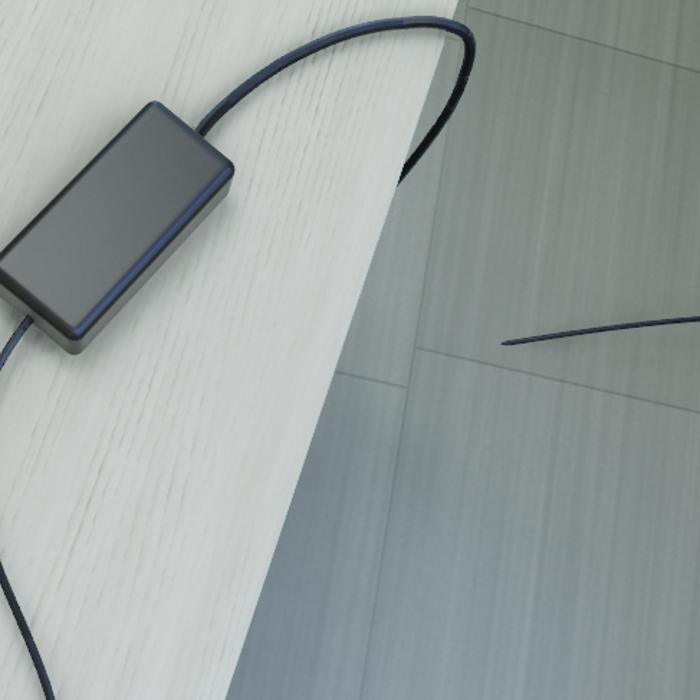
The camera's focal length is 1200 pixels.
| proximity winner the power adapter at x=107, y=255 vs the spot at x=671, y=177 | the power adapter at x=107, y=255 |
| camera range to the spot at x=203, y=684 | 499 millimetres |
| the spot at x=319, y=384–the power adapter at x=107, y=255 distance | 112 millimetres |
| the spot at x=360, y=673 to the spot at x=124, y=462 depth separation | 730 millimetres |
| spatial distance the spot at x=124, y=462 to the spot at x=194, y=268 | 96 millimetres |
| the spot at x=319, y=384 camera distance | 548 millimetres |
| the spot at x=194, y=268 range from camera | 550 millimetres |
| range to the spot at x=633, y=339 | 1430 millimetres |
